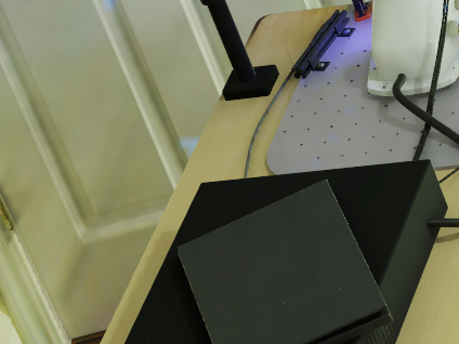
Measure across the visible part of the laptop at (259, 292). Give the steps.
True size ≈ 22.9 cm
Edge pixels: (202, 317), (360, 249)
Size in pixels = √((360 - 202)² + (317 - 249)²) = 172 px
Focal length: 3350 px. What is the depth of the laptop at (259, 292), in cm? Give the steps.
Distance = focal length × true size / size in pixels = 3350 × 22.9 / 172 = 446.0 cm
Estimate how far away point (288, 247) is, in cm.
452.7
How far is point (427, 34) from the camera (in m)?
4.898
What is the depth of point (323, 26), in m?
5.184
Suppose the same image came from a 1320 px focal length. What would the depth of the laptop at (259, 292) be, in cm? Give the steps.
Distance = focal length × true size / size in pixels = 1320 × 22.9 / 172 = 175.7 cm
